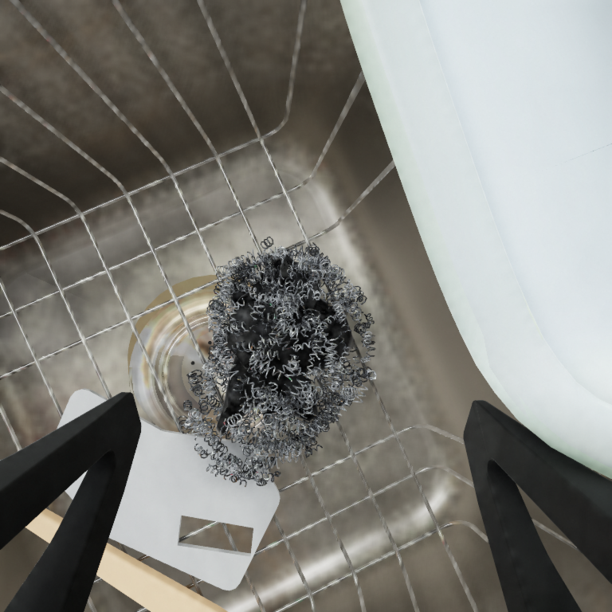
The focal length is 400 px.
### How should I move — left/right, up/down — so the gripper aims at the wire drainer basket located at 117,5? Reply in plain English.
0.057 m left and 0.098 m up, roughly.

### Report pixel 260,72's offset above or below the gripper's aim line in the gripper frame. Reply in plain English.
The TCP, moving up or down in the gripper frame to center on pixel 260,72, needs to go 0.081 m up.

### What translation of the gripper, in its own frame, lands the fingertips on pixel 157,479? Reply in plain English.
Using the gripper's own axes, the move from the fingertips to pixel 157,479 is 0.071 m left, 0.089 m down and 0.044 m forward.

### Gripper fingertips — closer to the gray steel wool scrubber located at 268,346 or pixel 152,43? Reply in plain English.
The gray steel wool scrubber located at 268,346 sits closer.

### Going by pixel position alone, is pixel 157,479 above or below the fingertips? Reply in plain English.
In the photo, pixel 157,479 is below the fingertips.

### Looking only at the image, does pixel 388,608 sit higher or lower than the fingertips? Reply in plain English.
In the image, pixel 388,608 appears lower than the fingertips.

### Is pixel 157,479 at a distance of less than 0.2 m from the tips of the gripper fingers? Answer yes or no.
Yes

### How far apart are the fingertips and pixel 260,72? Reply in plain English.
Close to 0.162 m.

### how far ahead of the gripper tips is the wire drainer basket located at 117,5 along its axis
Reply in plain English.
Still 0.070 m.

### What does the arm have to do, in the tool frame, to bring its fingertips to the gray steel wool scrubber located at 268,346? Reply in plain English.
Move 0.015 m left, 0.017 m down and 0.054 m forward.

